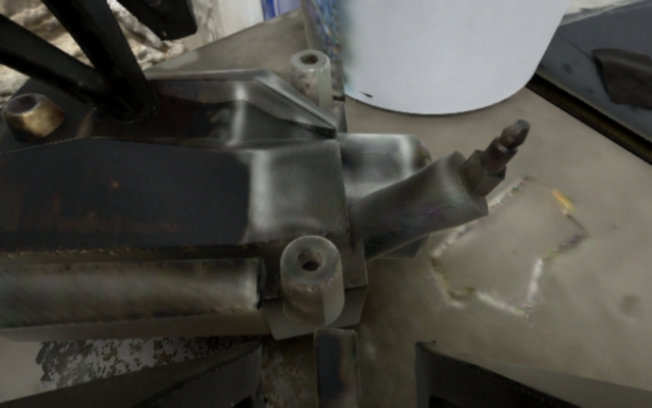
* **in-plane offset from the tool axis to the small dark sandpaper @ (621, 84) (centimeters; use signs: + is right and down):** 17, -10
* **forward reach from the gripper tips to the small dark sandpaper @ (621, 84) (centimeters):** 13
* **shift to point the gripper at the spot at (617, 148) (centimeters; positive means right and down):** 16, -6
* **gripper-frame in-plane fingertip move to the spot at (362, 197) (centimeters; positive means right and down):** 1, -4
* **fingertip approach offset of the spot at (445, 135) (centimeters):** 12
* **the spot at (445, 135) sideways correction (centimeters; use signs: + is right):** 7
